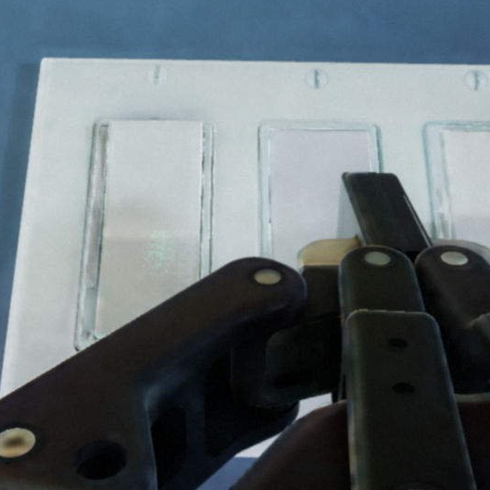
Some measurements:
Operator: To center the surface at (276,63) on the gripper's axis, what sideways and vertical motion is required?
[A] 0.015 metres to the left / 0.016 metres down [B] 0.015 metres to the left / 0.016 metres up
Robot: [B]
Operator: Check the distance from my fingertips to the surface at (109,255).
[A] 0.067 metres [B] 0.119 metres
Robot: [A]
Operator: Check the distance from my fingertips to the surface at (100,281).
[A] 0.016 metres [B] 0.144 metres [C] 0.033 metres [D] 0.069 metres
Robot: [D]
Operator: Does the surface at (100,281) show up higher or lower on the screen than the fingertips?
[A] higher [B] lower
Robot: [B]
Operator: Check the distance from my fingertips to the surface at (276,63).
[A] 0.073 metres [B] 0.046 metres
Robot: [A]
